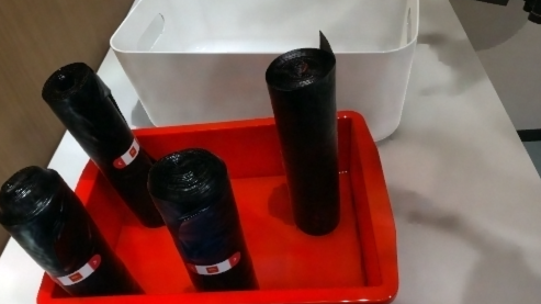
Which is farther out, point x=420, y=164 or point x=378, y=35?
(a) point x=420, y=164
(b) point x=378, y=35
b
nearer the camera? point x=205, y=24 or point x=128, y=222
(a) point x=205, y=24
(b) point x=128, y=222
b
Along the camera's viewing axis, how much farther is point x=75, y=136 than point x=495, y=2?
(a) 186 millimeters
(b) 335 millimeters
a
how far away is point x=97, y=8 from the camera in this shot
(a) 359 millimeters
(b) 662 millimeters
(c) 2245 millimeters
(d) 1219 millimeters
b
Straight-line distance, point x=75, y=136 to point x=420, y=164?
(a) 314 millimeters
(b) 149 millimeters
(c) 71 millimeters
a
